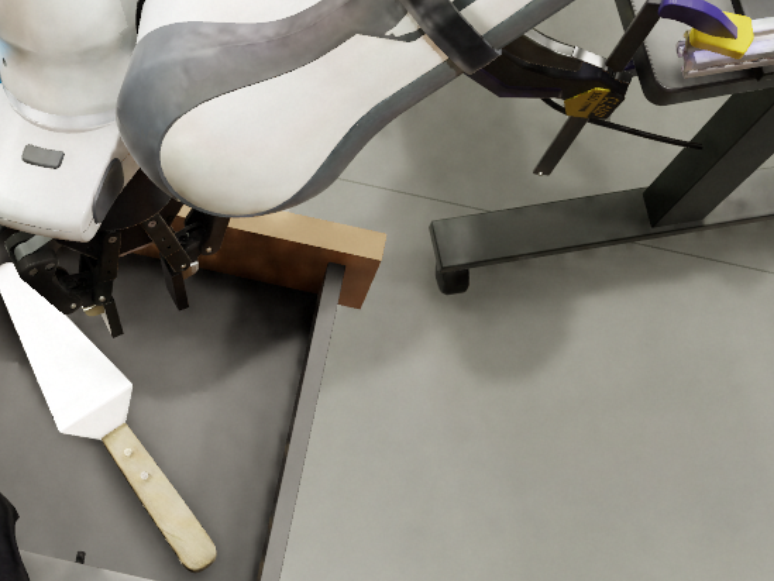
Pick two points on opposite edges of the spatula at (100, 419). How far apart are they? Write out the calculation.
Actual span ≈ 4.8 cm
Opposite edges: (82, 437), (132, 390)
Apparent span = √((132 − 82)² + (437 − 390)²) = 69 px
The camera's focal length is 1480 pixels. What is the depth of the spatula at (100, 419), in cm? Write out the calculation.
Distance = focal length × actual span ÷ apparent span = 1480 × 4.8 ÷ 69 = 103.0 cm
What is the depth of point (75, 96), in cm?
70.9
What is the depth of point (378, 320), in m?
1.816
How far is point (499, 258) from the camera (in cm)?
174.9
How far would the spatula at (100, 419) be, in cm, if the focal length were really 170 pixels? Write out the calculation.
Distance = focal length × actual span ÷ apparent span = 170 × 4.8 ÷ 69 = 11.8 cm
